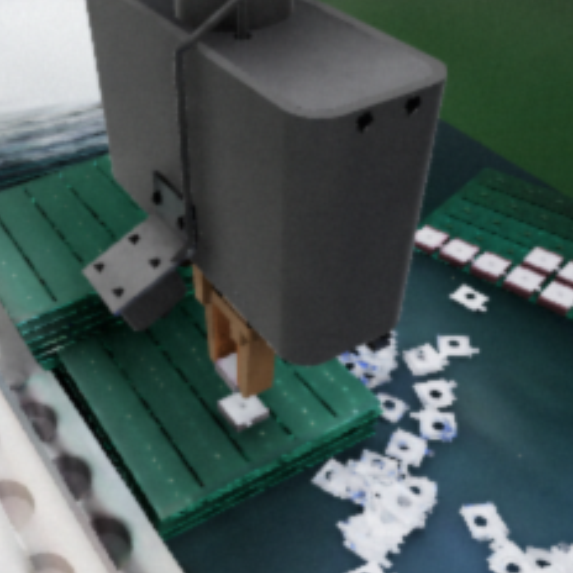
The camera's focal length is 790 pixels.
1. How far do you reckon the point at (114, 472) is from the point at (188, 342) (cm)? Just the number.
7.7
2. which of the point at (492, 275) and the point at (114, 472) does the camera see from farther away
point at (492, 275)
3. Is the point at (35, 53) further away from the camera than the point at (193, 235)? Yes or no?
yes
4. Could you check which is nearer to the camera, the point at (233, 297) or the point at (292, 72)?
point at (292, 72)
